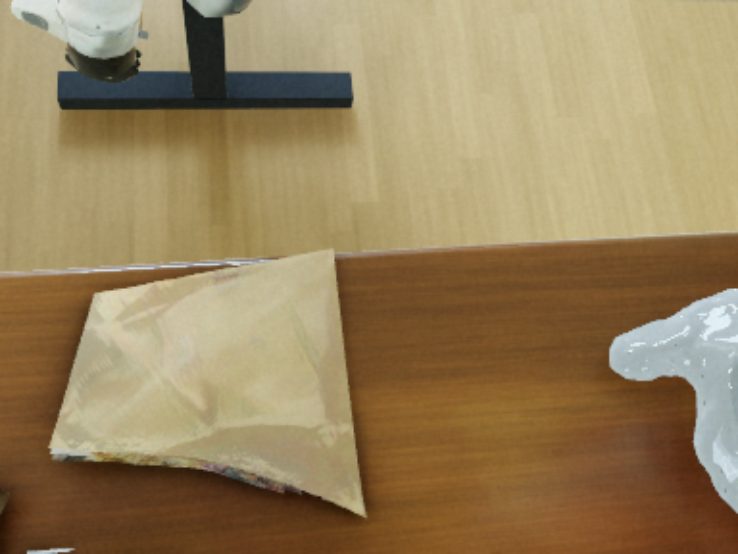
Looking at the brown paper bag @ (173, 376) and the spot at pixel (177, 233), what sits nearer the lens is the brown paper bag @ (173, 376).
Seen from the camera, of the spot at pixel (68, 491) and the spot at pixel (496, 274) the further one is the spot at pixel (496, 274).
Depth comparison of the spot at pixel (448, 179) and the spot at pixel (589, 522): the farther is the spot at pixel (448, 179).
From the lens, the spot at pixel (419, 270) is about 60.2 cm away.
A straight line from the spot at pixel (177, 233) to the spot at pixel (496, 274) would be 120.5 cm long.
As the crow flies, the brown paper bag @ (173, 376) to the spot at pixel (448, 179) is 136.1 cm.
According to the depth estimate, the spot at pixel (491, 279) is 60.7 cm from the camera.
